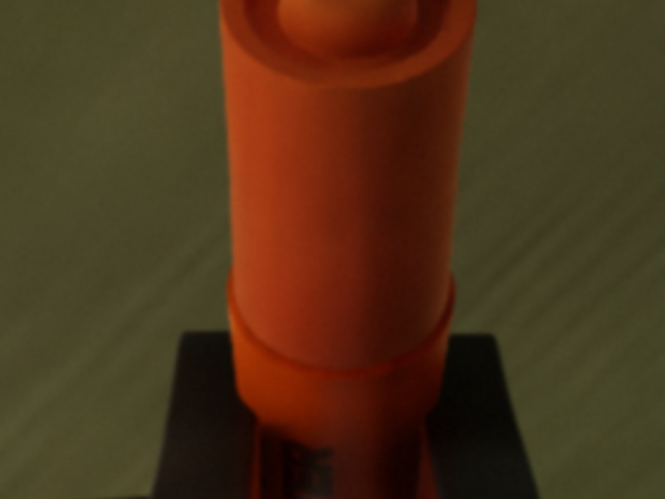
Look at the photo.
viewer distance to the point at (456, 412): 0.123 m
camera-to-point at (138, 215) distance: 0.264 m
how much farther the point at (120, 218) is than the point at (296, 184): 0.165 m
the point at (107, 355) observed depth: 0.276 m
